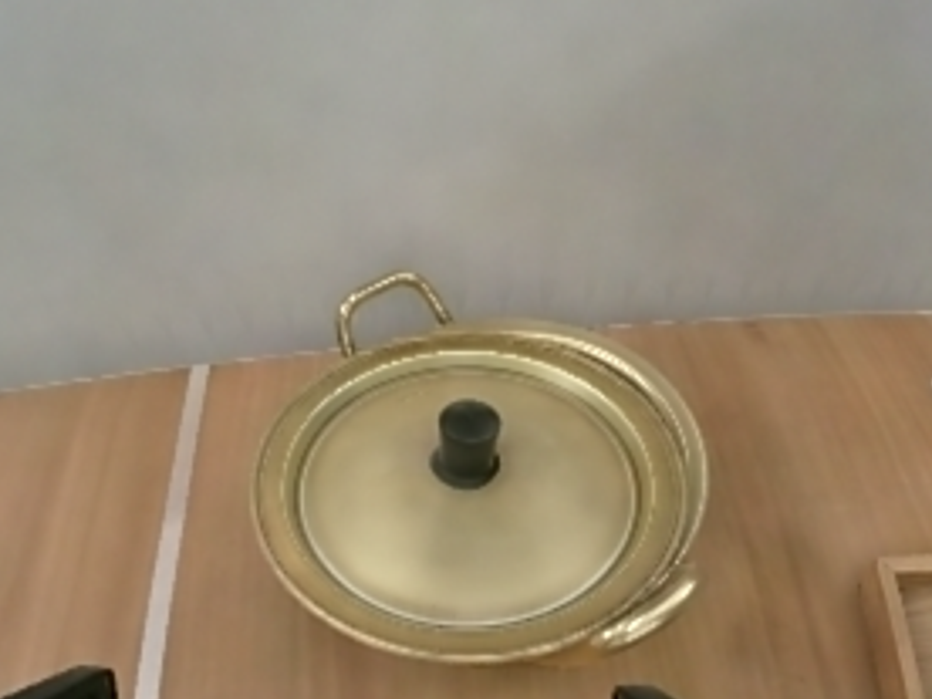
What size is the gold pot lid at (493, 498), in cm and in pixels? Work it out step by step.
Physical span ~ 16.6 cm
Endpoints: (250, 498), (684, 498)
Span in the image = 684 - 250 = 434 px
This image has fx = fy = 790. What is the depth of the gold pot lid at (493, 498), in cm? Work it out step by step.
Distance = focal length * physical span / span in the image = 790 * 16.6 / 434 = 30.2 cm
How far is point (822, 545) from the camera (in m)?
0.347
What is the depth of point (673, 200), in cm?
37.5
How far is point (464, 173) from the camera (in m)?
0.362
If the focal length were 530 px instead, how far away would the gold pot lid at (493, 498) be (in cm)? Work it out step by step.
Distance = focal length * physical span / span in the image = 530 * 16.6 / 434 = 20.3 cm
